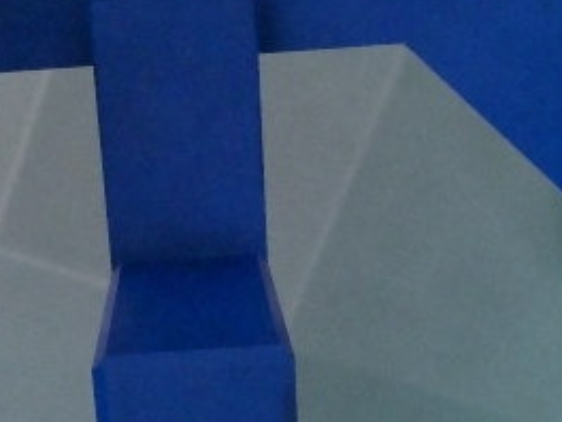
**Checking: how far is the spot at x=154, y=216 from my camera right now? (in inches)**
3.5 in

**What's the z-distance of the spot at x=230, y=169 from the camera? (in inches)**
3.5 in

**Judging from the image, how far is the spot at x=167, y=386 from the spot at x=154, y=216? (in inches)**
0.9 in

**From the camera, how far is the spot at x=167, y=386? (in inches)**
2.7 in

